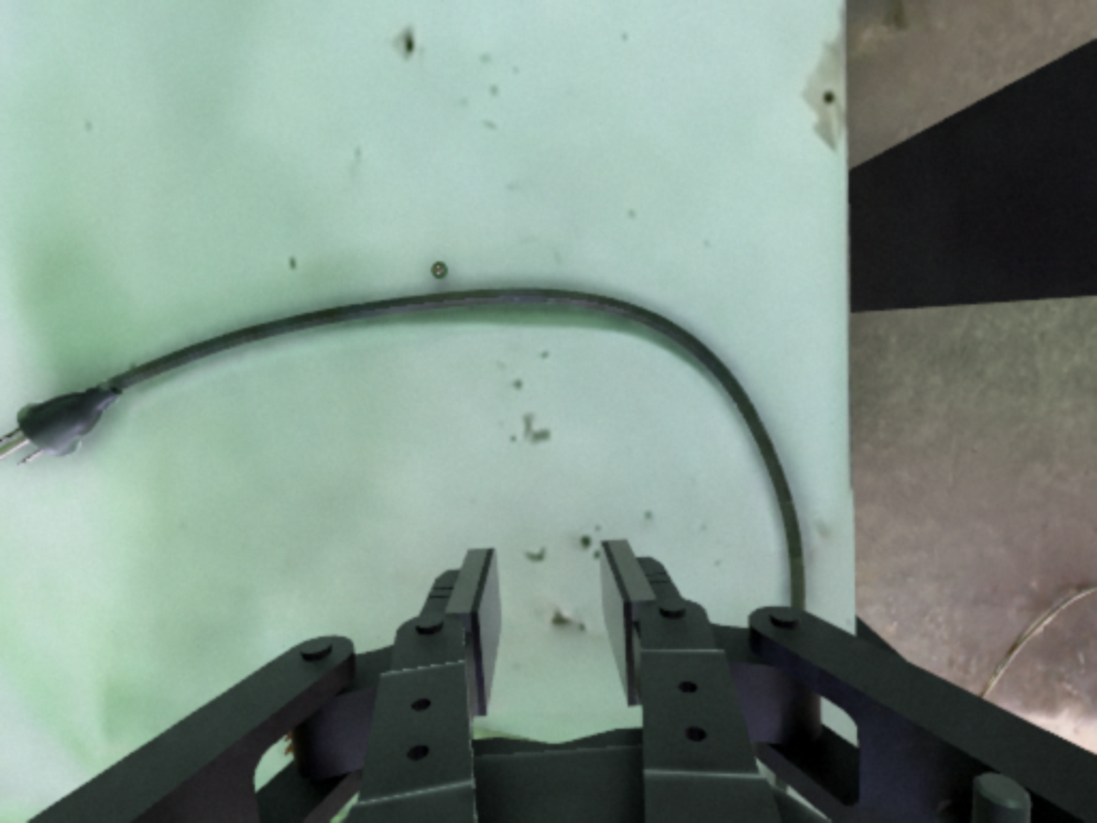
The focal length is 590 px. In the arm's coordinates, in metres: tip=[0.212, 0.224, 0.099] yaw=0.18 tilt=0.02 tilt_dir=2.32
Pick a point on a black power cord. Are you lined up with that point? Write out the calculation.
Black power cord: at (35, 419)
Where the gripper would land: (546, 467)
Gap right in the image ≈ -0.219 m
Gap up in the image ≈ 0.040 m
Image right, in the arm's axes = (cos(yaw), sin(yaw)) = (cos(0.18), sin(0.18)) = (0.984, 0.179)
Image up, in the arm's axes = (-sin(yaw), cos(yaw)) = (-0.179, 0.984)
Move = gap right × image right + gap up × image up = -0.219 × (0.984, 0.179) + 0.040 × (-0.179, 0.984) = (-0.223, 0.000) m
New position = tip + move = (0.212, 0.224) + (-0.223, 0.000) = (-0.011, 0.224) m
Length of the move = √((-0.223)² + 0.000²) = 0.223 m
Lined up (within 0.02 m)? 0.223 ≥ 0.02, so no
